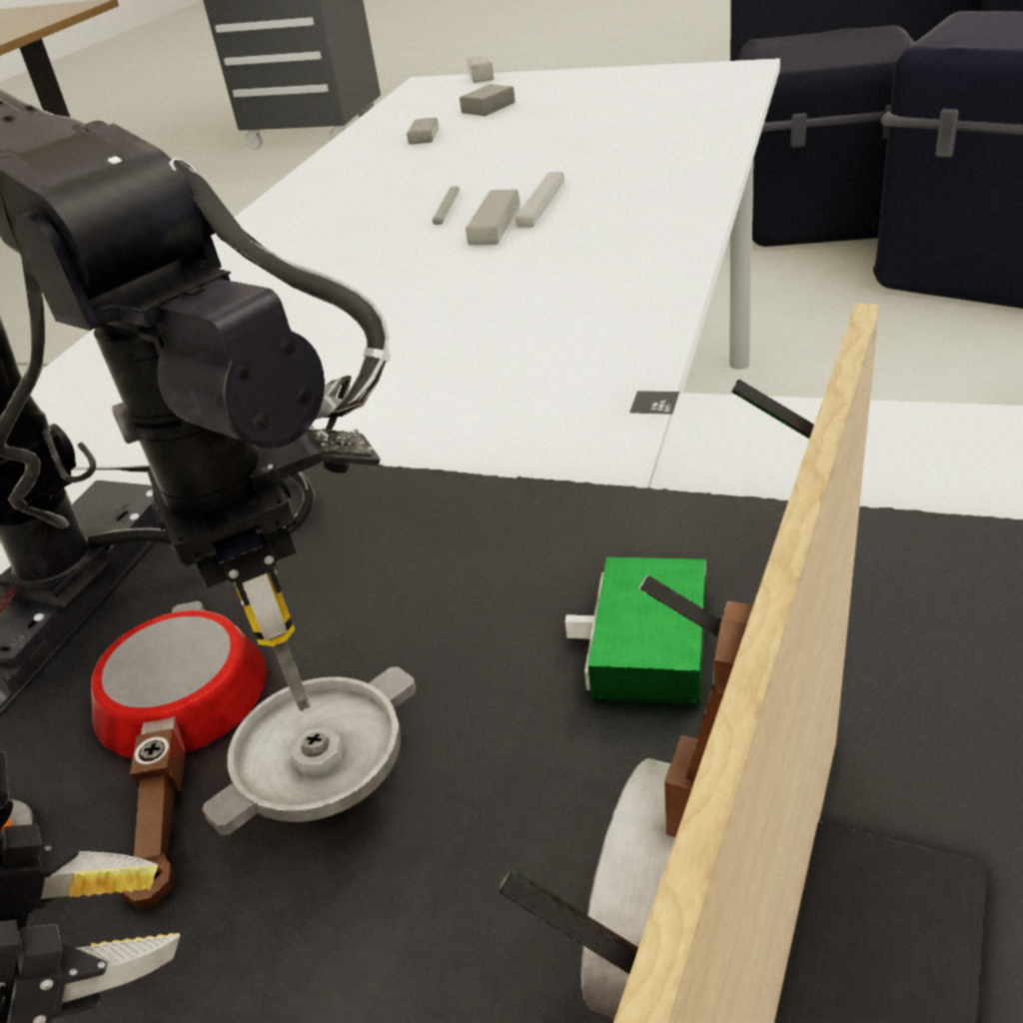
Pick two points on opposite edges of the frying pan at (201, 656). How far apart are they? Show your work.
Real span ~ 13.3 cm
Opposite edges: (93, 726), (252, 642)
Span in pixels = sqrt((252 - 93)**2 + (726 - 642)**2) = 180 px
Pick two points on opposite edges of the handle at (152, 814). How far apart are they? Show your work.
Real span ~ 12.6 cm
Opposite edges: (145, 907), (160, 730)
Span in pixels = sqrt((160 - 145)**2 + (907 - 730)**2) = 178 px
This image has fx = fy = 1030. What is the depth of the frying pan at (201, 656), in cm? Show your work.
Distance from the camera = focal length * real span / span in pixels = 1030 * 13.3 / 180 = 76.1 cm
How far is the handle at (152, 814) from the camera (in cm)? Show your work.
Distance from the camera = focal length * real span / span in pixels = 1030 * 12.6 / 178 = 72.9 cm
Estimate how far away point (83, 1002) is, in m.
0.48
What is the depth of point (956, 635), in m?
0.78
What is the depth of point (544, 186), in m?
1.68
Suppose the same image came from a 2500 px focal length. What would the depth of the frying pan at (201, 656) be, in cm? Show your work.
Distance from the camera = focal length * real span / span in pixels = 2500 * 13.3 / 180 = 184.7 cm
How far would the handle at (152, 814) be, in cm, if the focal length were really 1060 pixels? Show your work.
Distance from the camera = focal length * real span / span in pixels = 1060 * 12.6 / 178 = 75.0 cm
